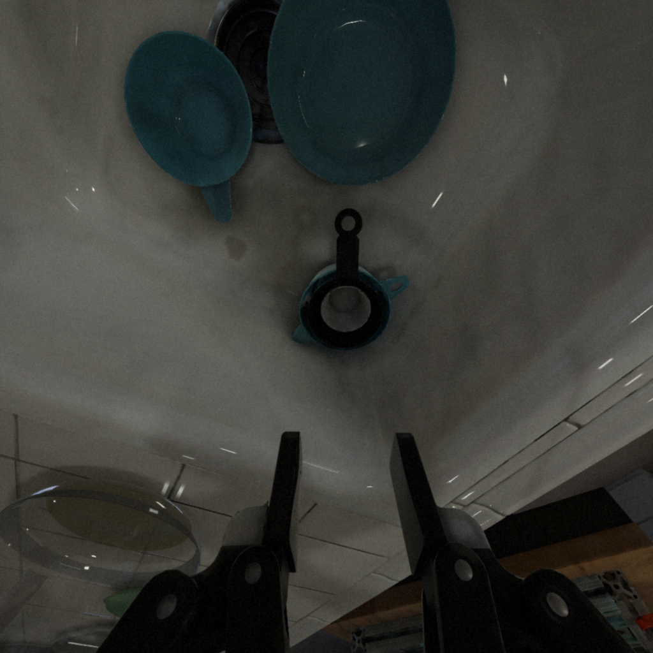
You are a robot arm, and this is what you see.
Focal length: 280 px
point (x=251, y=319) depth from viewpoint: 311 mm.
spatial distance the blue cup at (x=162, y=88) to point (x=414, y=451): 330 mm.
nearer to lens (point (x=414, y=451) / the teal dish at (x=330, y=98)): Point (x=414, y=451).
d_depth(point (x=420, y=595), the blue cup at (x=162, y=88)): 282 mm.
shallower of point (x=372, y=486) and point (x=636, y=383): Point (x=636, y=383).
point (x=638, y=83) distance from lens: 178 mm.
